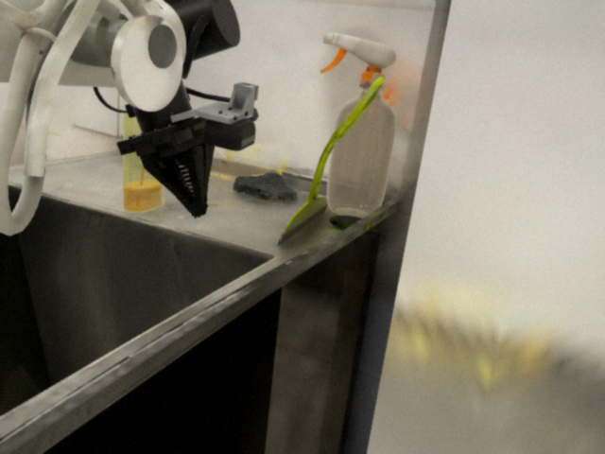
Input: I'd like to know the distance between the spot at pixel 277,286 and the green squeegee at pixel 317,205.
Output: 23.5 centimeters
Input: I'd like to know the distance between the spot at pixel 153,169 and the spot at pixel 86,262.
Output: 24.0 centimeters
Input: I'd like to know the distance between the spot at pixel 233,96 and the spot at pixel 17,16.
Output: 31.0 centimeters
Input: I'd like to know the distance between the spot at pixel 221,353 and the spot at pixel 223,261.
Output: 13.7 centimeters
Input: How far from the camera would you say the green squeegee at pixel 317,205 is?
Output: 71.8 centimeters
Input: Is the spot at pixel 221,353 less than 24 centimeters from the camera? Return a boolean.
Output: false
